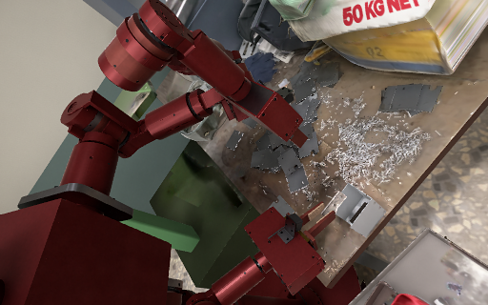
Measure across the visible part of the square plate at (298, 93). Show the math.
True size: about 7.3 cm
Edges: (295, 95), (314, 84)
Size in pixels = sqrt((314 - 295)^2 + (95 - 84)^2) = 22 px
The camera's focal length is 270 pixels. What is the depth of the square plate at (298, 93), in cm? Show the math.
Distance = focal length * true size / size in pixels = 270 * 7.3 / 22 = 89.6 cm
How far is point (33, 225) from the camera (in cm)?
41.8
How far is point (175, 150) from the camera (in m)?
2.318
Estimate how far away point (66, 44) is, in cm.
164.3
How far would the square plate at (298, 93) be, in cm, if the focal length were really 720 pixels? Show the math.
Distance = focal length * true size / size in pixels = 720 * 7.3 / 22 = 238.9 cm
